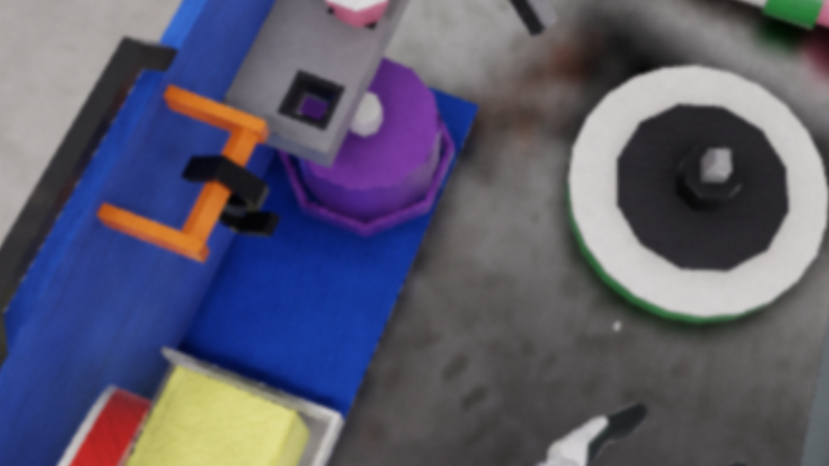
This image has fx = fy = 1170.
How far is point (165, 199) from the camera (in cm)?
46.8
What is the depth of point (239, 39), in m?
0.485
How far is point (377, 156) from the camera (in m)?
0.563
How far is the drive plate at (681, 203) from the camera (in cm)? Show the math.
Actual span ≈ 9.2 cm
Edges: (617, 187), (787, 187)
Apparent span = 787 - 617 = 170 px
Depth = focal length * actual span / apparent span = 1170 * 9.2 / 170 = 63.3 cm
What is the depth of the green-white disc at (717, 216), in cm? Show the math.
Actual span ≈ 14.0 cm
Edges: (601, 100), (789, 287)
Apparent span = sqrt((789 - 601)^2 + (287 - 100)^2) = 265 px
Depth = focal length * actual span / apparent span = 1170 * 14.0 / 265 = 61.8 cm
